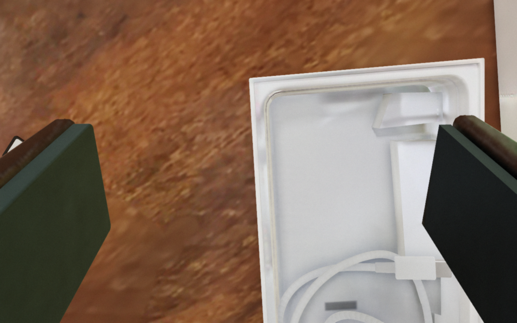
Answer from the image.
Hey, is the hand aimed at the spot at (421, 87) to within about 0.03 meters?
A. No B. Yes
A. No
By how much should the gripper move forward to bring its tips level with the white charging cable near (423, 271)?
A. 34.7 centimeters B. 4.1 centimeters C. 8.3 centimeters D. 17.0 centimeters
C. 8.3 centimeters
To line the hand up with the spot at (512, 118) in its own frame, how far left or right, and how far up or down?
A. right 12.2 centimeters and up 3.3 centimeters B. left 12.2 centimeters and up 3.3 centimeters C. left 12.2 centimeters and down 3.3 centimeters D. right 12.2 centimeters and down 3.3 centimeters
D. right 12.2 centimeters and down 3.3 centimeters
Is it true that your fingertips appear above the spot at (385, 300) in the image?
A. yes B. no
A. yes
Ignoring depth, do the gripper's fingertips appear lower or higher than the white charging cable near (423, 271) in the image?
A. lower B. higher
B. higher
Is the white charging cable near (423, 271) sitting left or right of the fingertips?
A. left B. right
B. right
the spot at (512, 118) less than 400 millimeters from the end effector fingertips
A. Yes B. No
A. Yes
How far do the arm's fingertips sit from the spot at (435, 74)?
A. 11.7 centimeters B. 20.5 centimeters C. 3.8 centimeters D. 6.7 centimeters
A. 11.7 centimeters
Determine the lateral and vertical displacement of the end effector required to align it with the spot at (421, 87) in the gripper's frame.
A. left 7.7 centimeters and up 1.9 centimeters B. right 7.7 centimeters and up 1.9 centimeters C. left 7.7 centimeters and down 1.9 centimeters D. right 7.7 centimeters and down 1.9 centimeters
D. right 7.7 centimeters and down 1.9 centimeters
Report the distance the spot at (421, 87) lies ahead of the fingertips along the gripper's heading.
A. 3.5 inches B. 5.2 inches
B. 5.2 inches
